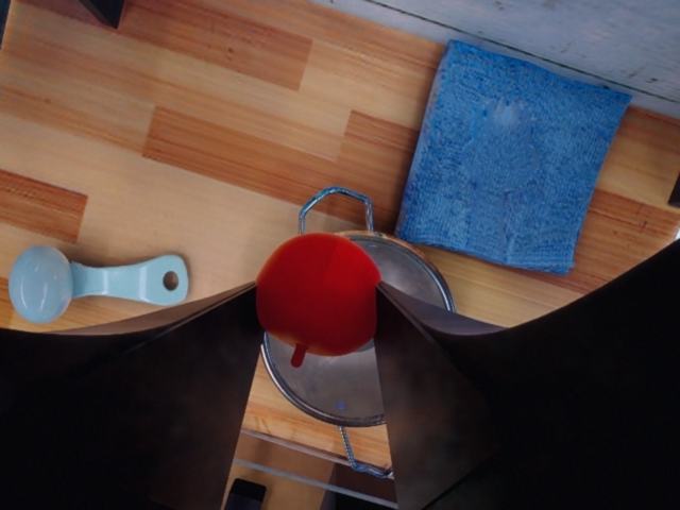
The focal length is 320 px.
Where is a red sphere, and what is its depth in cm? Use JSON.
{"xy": [327, 312], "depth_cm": 9.4}
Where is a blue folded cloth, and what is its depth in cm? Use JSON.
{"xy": [511, 122], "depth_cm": 17.1}
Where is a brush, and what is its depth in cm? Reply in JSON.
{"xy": [46, 300], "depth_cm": 15.9}
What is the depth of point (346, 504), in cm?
46.8
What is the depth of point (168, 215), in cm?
18.2
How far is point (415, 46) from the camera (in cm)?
17.6
